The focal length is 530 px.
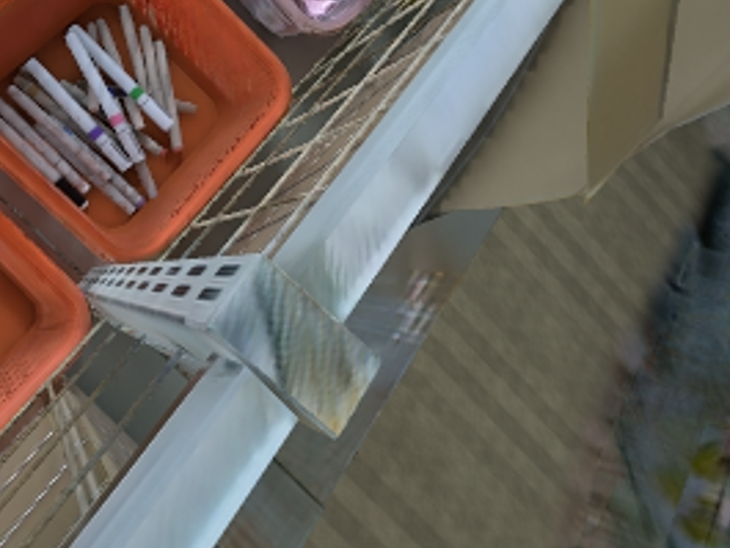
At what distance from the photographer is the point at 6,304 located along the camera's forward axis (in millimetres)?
418

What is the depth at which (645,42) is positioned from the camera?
0.148m

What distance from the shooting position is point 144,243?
422mm

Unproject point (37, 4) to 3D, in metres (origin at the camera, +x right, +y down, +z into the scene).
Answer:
(-0.289, -0.238, 0.368)

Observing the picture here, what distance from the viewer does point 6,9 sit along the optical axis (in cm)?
33.6

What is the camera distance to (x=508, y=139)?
23.6cm

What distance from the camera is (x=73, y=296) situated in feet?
1.218

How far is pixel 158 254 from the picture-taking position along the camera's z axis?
412 millimetres

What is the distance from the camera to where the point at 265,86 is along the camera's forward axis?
0.494 meters

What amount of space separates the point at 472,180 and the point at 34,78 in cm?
42.3

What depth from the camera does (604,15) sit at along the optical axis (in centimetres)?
12.8

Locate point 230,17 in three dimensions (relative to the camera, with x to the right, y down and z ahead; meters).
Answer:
(-0.129, -0.244, 0.449)

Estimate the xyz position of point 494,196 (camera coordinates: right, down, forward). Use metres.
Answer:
(0.037, -0.031, 0.204)
